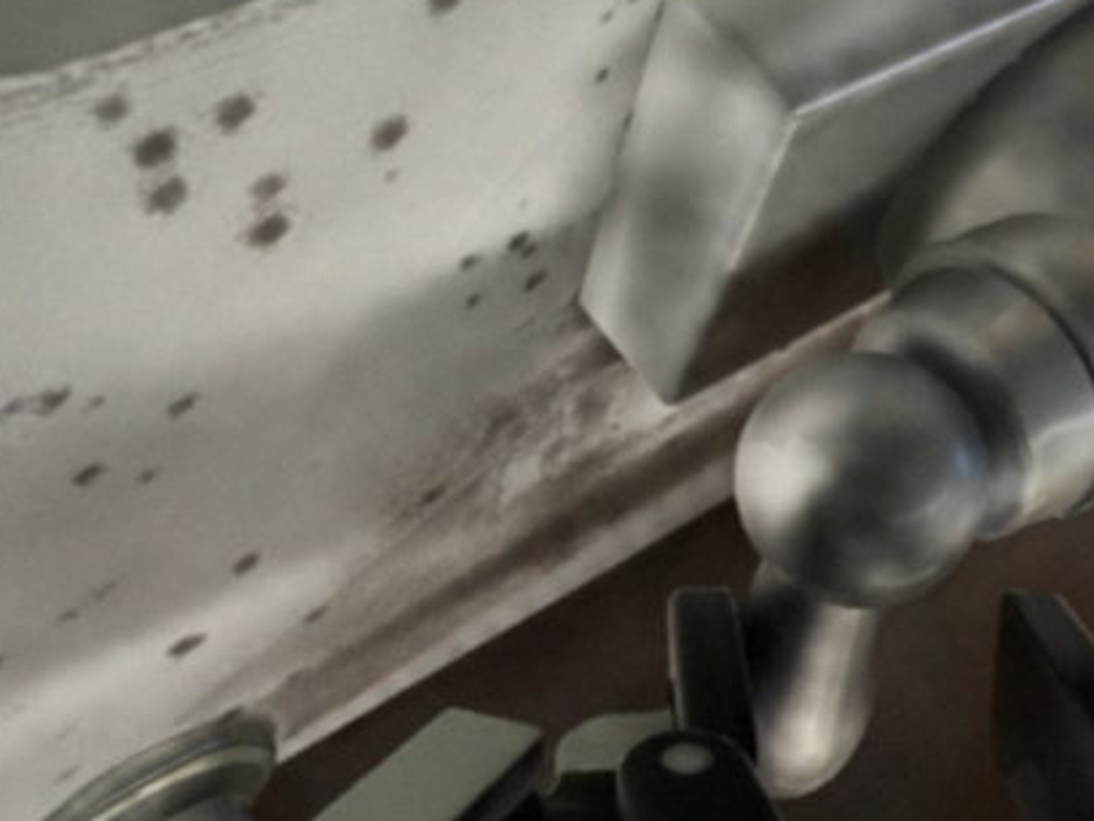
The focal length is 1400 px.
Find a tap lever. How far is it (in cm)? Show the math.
Location: (910, 460)
Edges: (751, 413), (938, 580)
Size in the image = sqrt((938 - 751)^2 + (580 - 413)^2) = 251 px
Real size ≈ 2.3 cm
Depth = focal length * real size / size in the image = 1400 * 2.3 / 251 = 12.8 cm
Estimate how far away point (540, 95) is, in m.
0.13
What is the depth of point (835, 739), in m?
0.16
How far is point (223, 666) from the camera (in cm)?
19.0
